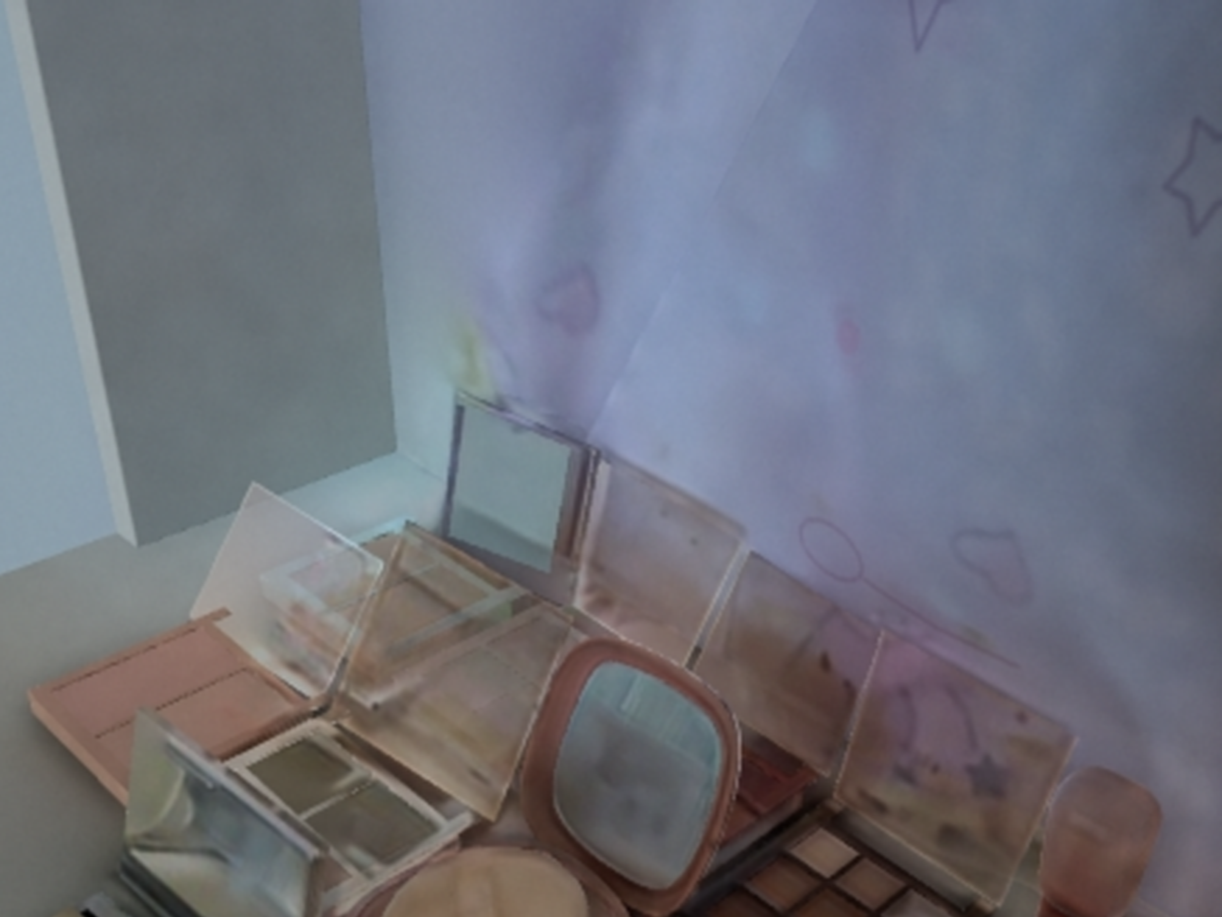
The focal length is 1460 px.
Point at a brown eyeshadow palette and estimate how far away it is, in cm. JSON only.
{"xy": [801, 907], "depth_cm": 42.6}
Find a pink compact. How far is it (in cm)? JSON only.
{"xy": [616, 703], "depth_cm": 43.4}
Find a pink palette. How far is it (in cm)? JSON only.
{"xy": [300, 624], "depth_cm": 49.5}
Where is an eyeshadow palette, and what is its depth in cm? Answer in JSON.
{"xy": [787, 689], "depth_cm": 48.5}
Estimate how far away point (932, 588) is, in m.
0.397
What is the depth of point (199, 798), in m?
0.377
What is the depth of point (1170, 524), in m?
0.318
